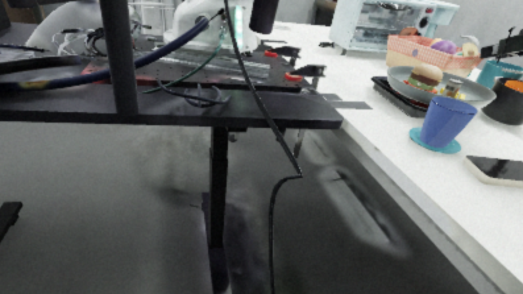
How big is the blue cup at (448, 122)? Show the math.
Actual span ≈ 10.2 cm
Edges: (440, 147), (456, 98)
Apparent span = √((456 - 440)² + (147 - 98)²) = 52 px
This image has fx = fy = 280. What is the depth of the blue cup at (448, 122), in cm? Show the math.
Distance = focal length × actual span / apparent span = 280 × 10.2 / 52 = 54.9 cm
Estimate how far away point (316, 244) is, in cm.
129.4
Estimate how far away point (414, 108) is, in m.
0.635
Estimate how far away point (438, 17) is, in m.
1.068
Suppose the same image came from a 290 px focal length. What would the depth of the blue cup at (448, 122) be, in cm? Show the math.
Distance = focal length × actual span / apparent span = 290 × 10.2 / 52 = 56.9 cm
